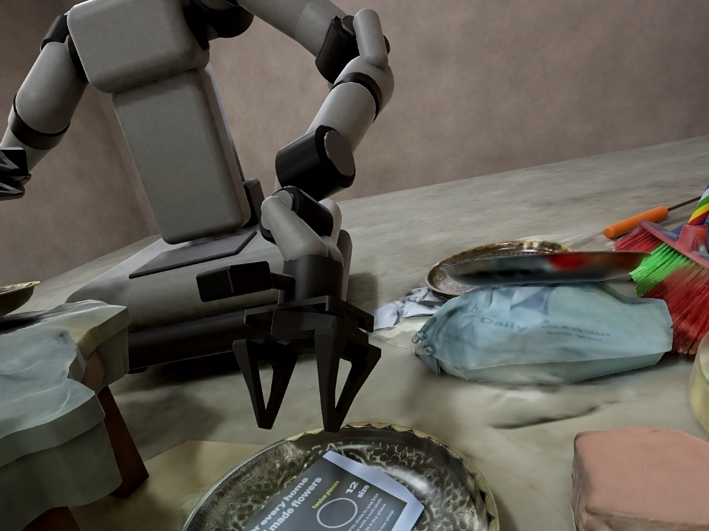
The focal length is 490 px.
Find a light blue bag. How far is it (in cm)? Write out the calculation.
Location: (598, 320)
Endpoints: (546, 282), (546, 383)
Size in the image = 383 - 282 = 101 px
True size ≈ 12.7 cm
Distance from the camera = focal length * true size / size in the image = 490 * 12.7 / 101 = 61.6 cm
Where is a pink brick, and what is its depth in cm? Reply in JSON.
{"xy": [616, 500], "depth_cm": 36.9}
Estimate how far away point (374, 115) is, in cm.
57.1
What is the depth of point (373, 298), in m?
1.031
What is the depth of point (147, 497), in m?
0.594
